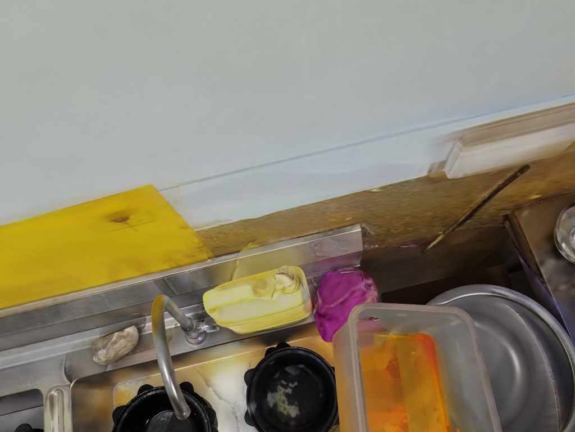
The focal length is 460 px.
> How far is the tap spout seen at <159, 329> from where the picture was taken?
The distance from the camera to the tap spout seen at <159, 329> comes out to 58.1 cm.
> Check: the yellow detergent jug seen at <240, 306> nearer than 50 cm to camera?
no
> Is the beige rag seen at <113, 345> in excess of 110 cm from the lens?
no
> Which would the camera see as farther away: the point at <94, 89> or the point at <372, 216>?
Between the point at <94, 89> and the point at <372, 216>, the more distant from the lens is the point at <372, 216>.
> What's the range from the camera to the point at <559, 207>?
From the look of it, the point at <559, 207> is 89.7 cm from the camera.
> Camera distance of the point at <243, 224>?
The point at <243, 224> has a depth from the camera of 67.9 cm.
